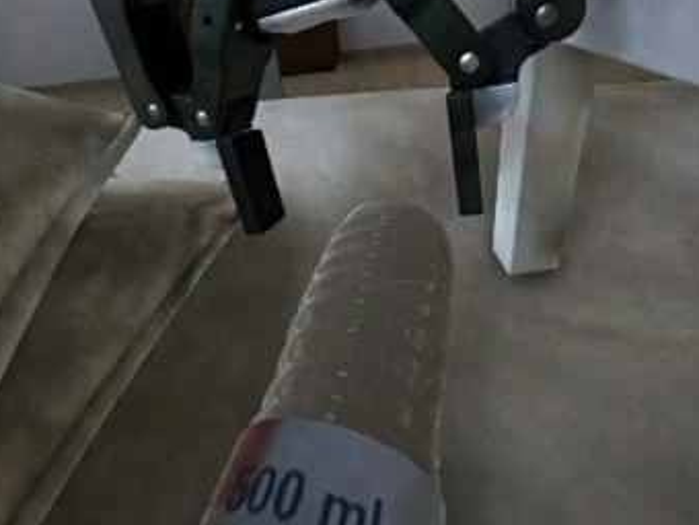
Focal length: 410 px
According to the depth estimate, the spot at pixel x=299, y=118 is 30cm from the camera.
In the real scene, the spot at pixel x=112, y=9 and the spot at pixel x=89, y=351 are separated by 11cm, point to point.
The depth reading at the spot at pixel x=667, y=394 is 16cm.
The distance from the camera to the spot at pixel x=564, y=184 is 20cm.
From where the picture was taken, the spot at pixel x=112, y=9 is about 12cm away.
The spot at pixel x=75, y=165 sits 11cm from the camera.
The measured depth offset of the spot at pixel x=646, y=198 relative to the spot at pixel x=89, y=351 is 14cm.
